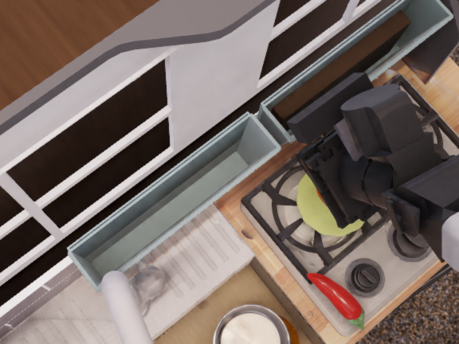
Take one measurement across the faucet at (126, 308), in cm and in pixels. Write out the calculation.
Physical size ≈ 2.6 cm
Endpoints: (110, 315), (137, 305)
Size in pixels = √((137 - 110)² + (315 - 305)²) = 29 px
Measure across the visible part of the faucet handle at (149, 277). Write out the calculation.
Physical size ≈ 2.9 cm
Endpoints: (140, 284), (160, 269)
Size in pixels = √((160 - 140)² + (284 - 269)²) = 25 px
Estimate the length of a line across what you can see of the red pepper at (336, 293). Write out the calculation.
Physical size ≈ 7.9 cm
Endpoints: (319, 274), (363, 323)
Size in pixels = √((363 - 319)² + (323 - 274)²) = 66 px
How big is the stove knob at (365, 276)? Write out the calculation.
Physical size ≈ 3.5 cm
Endpoints: (365, 263), (365, 292)
Size in pixels = 292 - 263 = 29 px
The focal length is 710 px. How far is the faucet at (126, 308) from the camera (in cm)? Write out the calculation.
Depth = focal length × physical size / size in pixels = 710 × 2.6 / 29 = 63.7 cm
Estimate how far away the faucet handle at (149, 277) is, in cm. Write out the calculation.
Depth = focal length × physical size / size in pixels = 710 × 2.9 / 25 = 82.4 cm
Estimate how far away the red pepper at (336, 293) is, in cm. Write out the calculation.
Depth = focal length × physical size / size in pixels = 710 × 7.9 / 66 = 85.0 cm
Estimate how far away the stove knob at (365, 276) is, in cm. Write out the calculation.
Depth = focal length × physical size / size in pixels = 710 × 3.5 / 29 = 85.7 cm
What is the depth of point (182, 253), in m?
0.895
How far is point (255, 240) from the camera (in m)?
0.904
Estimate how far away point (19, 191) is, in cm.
49.0
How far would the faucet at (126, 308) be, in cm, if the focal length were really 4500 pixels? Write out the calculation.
Depth = focal length × physical size / size in pixels = 4500 × 2.6 / 29 = 403.4 cm
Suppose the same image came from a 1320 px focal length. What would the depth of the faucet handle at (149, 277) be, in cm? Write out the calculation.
Depth = focal length × physical size / size in pixels = 1320 × 2.9 / 25 = 153.1 cm
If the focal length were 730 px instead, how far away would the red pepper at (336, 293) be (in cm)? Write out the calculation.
Depth = focal length × physical size / size in pixels = 730 × 7.9 / 66 = 87.4 cm
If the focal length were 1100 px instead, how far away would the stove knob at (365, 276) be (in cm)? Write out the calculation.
Depth = focal length × physical size / size in pixels = 1100 × 3.5 / 29 = 132.8 cm
